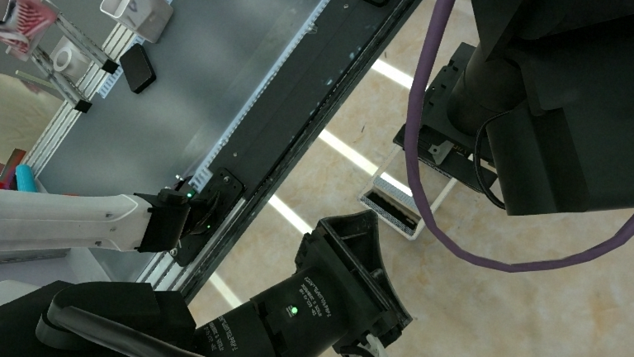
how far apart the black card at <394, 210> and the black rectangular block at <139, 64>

25.8 inches

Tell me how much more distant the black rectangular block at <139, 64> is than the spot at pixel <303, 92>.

4.5 inches

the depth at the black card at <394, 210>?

14.3 inches

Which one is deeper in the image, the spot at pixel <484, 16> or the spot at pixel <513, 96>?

the spot at pixel <513, 96>

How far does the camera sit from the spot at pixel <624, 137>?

3.8 inches

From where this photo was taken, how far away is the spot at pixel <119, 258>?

21.0 inches

